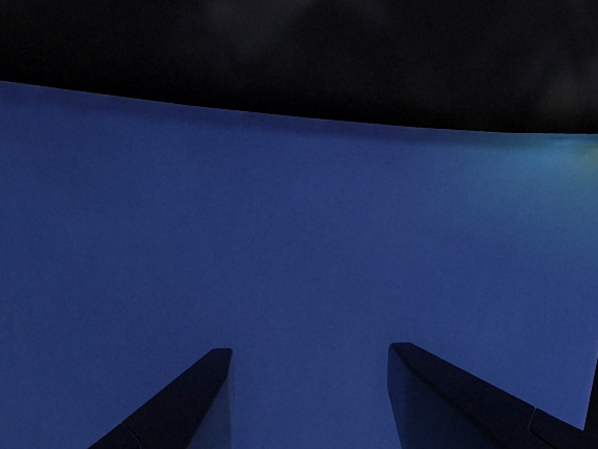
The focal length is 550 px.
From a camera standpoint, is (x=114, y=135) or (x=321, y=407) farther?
(x=321, y=407)

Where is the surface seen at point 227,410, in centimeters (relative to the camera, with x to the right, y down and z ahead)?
(-1.2, 3.1, 9.2)

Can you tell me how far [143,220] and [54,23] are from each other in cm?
5.1

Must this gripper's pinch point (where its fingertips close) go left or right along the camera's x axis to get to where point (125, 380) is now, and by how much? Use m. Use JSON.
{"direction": "left", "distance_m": 0.048}

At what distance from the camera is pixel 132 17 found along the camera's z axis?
0.131m

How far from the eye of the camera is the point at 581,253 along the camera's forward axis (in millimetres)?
146

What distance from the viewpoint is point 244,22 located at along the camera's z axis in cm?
13.3

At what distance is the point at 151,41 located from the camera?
13.3 centimetres

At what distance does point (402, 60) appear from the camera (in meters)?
0.139

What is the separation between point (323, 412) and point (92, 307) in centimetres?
6.7

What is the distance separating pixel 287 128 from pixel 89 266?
2.33 inches

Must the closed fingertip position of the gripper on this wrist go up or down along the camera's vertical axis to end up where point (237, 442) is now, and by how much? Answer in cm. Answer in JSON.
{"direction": "down", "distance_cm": 3.1}

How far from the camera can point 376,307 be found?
0.144 meters

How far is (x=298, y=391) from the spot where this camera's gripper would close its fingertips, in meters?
0.042

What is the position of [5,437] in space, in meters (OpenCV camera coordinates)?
(-0.078, 0.057, 0.145)

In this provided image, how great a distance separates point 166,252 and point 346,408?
65 millimetres

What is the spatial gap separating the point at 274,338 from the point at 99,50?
3.31 inches

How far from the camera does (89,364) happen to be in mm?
142

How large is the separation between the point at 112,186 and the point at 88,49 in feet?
0.111

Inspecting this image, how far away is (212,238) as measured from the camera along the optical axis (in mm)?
136

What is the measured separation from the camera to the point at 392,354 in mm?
105

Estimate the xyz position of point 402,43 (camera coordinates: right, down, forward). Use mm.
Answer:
(26, -45, 138)

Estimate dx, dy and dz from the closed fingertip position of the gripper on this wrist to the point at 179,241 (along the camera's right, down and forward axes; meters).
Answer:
(-0.032, -0.025, 0.026)
